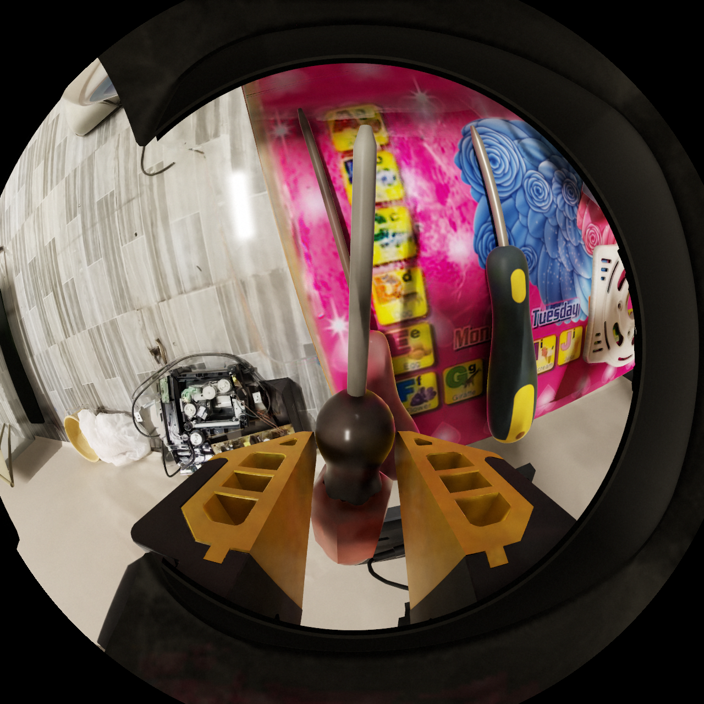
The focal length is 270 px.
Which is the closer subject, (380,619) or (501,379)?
(501,379)

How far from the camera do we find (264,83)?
0.089 meters

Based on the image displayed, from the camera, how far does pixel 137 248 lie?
0.375 meters

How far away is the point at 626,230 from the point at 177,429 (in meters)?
0.553

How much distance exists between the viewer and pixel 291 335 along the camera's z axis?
46.0 cm

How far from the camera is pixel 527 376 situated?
0.133 m

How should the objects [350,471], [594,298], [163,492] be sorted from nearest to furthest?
[350,471] → [594,298] → [163,492]

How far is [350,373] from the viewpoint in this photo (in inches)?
3.22

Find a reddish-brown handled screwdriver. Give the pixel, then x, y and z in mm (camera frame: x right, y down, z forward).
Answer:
(359, 446), at (2, 29, 80)

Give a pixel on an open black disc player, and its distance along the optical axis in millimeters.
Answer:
(239, 410), 452 millimeters

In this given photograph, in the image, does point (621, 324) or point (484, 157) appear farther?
point (621, 324)

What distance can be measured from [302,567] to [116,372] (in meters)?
0.675

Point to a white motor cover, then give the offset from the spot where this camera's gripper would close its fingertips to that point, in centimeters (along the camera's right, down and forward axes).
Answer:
(603, 312), offset (19.6, -6.4, 4.7)

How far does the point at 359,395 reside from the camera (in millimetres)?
84

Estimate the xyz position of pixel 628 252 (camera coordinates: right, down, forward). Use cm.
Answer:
(1.5, -0.5, 0.8)

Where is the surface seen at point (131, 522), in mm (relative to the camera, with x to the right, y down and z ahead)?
(-446, 345, 333)

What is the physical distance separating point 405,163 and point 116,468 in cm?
86.8

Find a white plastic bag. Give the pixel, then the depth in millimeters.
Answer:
[111, 437], 435 millimeters

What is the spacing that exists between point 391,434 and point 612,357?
0.226m

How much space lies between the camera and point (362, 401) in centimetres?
8.5

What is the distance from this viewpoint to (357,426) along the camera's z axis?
0.080 meters
